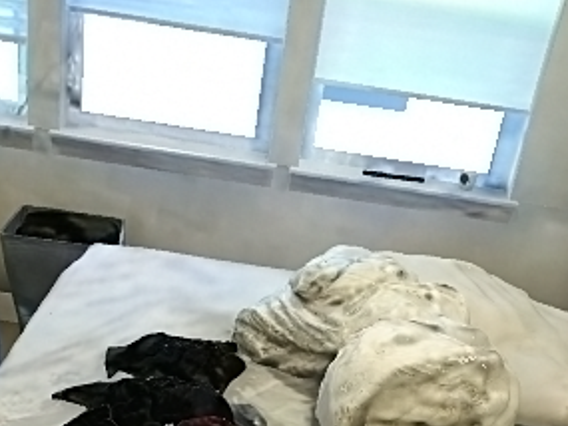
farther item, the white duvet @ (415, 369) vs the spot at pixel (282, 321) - the spot at pixel (282, 321)
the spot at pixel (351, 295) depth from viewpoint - 2.3 meters
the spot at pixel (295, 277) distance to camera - 2.5 meters
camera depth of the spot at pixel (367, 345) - 2.1 meters
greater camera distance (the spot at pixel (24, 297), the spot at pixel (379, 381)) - the spot at pixel (24, 297)
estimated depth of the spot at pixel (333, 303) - 2.3 meters
